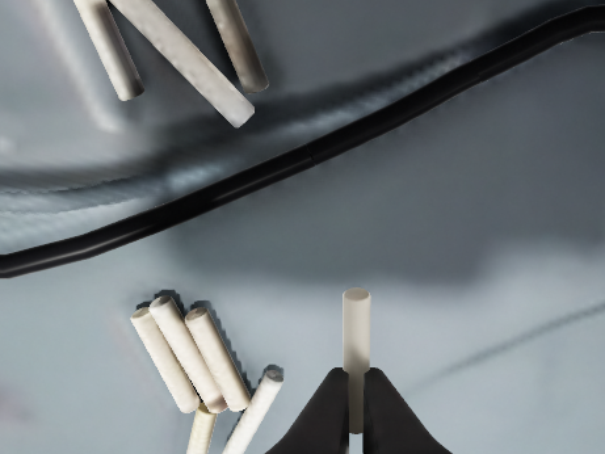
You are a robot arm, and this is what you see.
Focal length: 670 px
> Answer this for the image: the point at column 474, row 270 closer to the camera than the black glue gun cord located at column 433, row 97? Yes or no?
No
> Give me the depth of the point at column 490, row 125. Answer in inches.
The depth is 5.5 inches.
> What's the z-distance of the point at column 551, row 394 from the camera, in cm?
Around 16.6 centimetres.
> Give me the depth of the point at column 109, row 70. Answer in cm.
I'd estimate 13.5 centimetres.
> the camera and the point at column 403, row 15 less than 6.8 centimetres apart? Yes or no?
No
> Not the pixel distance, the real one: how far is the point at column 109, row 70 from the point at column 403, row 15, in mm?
They're about 59 millimetres apart.
